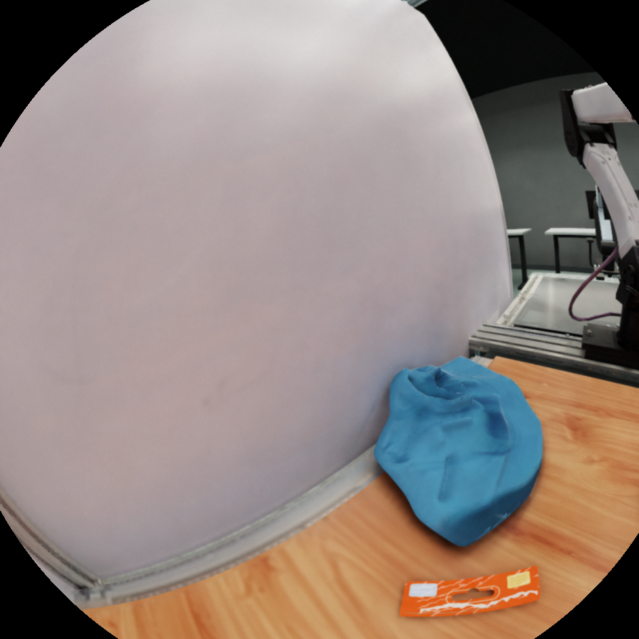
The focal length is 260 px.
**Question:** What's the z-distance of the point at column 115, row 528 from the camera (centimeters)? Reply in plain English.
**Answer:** The point at column 115, row 528 sits about 14.4 cm away.

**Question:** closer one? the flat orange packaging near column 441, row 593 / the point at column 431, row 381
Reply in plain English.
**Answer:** That would be the flat orange packaging near column 441, row 593.

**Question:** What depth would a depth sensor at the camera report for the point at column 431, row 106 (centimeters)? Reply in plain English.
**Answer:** 32.6 cm, roughly.

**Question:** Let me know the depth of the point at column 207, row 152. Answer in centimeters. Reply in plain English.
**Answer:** 17.5 cm from the camera.

